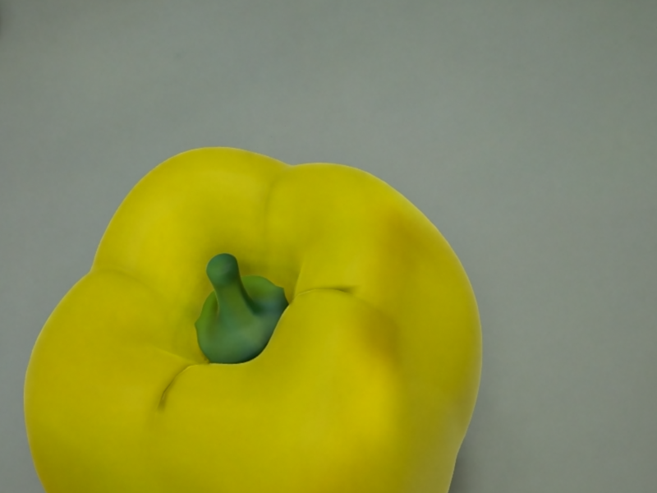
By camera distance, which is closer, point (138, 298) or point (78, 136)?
point (138, 298)

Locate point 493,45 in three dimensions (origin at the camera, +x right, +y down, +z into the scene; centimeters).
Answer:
(5.1, -6.2, 25.9)

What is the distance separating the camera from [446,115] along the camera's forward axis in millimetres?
246

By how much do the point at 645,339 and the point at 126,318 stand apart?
0.410 feet

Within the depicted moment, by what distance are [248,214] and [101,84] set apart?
168 mm

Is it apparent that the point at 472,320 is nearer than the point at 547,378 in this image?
Yes

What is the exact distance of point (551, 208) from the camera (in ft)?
0.725

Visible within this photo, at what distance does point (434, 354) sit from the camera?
127mm

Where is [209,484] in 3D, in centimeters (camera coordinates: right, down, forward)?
(-1.6, 3.1, 11.0)

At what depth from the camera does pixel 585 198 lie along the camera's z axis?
221 mm

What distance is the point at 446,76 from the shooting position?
0.255 metres

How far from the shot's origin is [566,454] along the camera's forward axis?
183mm

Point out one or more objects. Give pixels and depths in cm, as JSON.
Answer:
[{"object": "yellow pepper", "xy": [255, 320], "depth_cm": 13.0}]

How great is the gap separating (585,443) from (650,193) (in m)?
0.071

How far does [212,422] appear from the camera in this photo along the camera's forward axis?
0.109 meters

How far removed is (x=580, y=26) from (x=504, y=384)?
0.400 feet

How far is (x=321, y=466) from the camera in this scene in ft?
0.346

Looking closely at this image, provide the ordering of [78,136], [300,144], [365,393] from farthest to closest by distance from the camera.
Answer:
[78,136], [300,144], [365,393]
